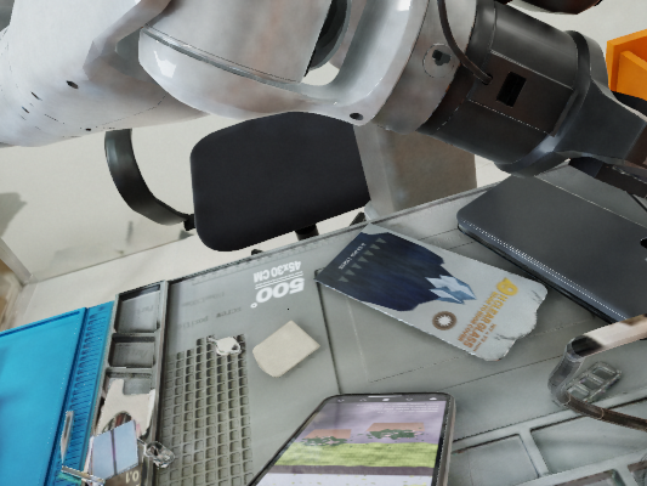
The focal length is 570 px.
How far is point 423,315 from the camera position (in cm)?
39.6

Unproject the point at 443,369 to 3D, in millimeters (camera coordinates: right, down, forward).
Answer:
(77, 81, 364)

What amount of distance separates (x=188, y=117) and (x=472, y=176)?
365mm

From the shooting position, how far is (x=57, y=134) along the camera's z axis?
37.2 centimetres

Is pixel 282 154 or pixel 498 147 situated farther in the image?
pixel 282 154

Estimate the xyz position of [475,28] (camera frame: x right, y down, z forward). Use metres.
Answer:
(0.064, -0.090, 0.239)

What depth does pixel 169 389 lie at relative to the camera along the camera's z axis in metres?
0.41

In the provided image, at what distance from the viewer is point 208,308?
461mm

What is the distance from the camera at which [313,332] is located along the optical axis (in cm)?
41.4

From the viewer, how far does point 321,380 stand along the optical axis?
0.38 m

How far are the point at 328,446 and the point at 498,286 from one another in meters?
0.19

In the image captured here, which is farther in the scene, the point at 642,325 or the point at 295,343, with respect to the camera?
the point at 295,343

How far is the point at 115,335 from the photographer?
45.3cm

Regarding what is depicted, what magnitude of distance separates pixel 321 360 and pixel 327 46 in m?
0.21

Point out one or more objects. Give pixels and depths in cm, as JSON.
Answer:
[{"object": "dark grey rounded slab", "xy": [578, 238], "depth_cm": 39.5}, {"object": "screen protector package", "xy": [469, 314], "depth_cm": 38.7}]

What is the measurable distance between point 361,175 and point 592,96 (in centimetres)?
81.0

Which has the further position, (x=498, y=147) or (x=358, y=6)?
(x=358, y=6)

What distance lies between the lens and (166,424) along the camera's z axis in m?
0.39
